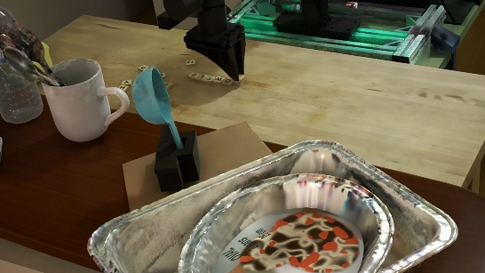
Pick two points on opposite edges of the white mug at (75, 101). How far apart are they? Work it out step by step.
True size ≈ 9.4 cm
Edges: (54, 121), (103, 76)
Apparent size = sqrt((103 - 54)^2 + (121 - 76)^2) = 67 px
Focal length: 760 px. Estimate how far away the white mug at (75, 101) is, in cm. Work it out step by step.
Depth = focal length * true size / apparent size = 760 * 9.4 / 67 = 106.6 cm
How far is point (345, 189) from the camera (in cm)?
85.7
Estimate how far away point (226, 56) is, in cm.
147.8
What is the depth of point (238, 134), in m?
1.07
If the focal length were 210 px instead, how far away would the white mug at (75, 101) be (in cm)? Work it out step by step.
Depth = focal length * true size / apparent size = 210 * 9.4 / 67 = 29.5 cm
